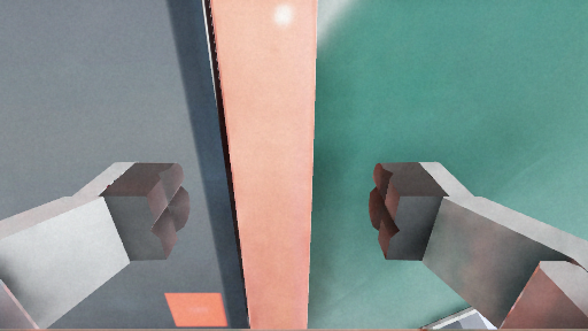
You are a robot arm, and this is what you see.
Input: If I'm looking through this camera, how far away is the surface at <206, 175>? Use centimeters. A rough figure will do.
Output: ~9 cm.
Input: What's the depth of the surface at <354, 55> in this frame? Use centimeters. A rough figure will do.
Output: ~9 cm.
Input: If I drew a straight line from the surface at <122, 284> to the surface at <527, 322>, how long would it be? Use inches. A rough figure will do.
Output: ~5 in.
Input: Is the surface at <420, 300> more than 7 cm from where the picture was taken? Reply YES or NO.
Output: YES.
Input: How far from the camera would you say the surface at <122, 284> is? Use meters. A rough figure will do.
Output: ~0.12 m.
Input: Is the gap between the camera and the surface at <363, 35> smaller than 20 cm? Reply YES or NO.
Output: YES.
